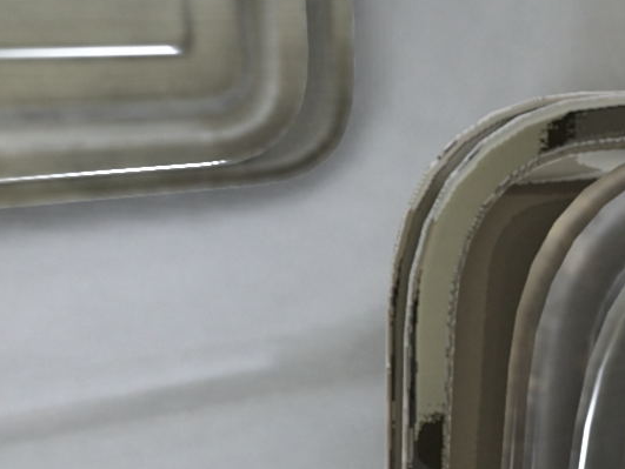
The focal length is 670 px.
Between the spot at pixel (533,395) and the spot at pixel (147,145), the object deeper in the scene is the spot at pixel (147,145).
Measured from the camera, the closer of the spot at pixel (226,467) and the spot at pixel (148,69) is the spot at pixel (226,467).
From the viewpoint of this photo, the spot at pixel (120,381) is 0.225 m away.
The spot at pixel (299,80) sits 0.285 m from the camera.
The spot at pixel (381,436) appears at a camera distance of 0.231 m.
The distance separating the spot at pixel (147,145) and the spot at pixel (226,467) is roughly 0.130 m.
